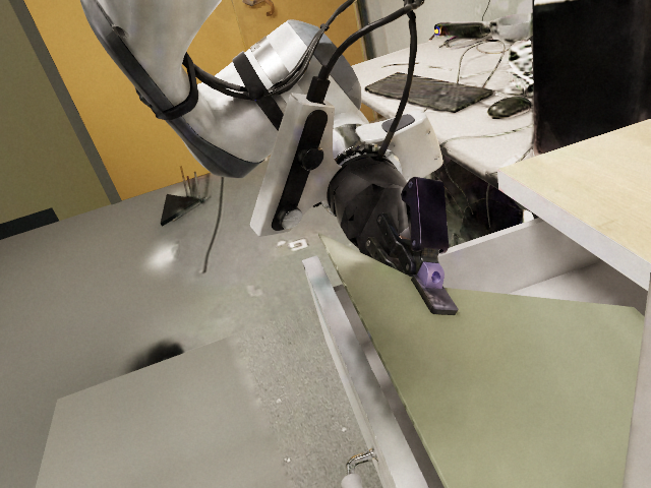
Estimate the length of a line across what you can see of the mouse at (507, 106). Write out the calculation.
Physical size ≈ 9.8 cm
Opposite edges: (487, 111), (530, 102)
Size in pixels = sqrt((530 - 487)^2 + (111 - 102)^2) = 44 px
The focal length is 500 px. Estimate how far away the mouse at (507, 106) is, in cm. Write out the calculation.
Depth = focal length * physical size / size in pixels = 500 * 9.8 / 44 = 111.4 cm
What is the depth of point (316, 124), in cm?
42.0
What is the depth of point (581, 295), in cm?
60.3
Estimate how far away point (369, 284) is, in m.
0.362
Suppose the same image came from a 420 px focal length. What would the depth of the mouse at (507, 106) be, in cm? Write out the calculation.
Depth = focal length * physical size / size in pixels = 420 * 9.8 / 44 = 93.5 cm
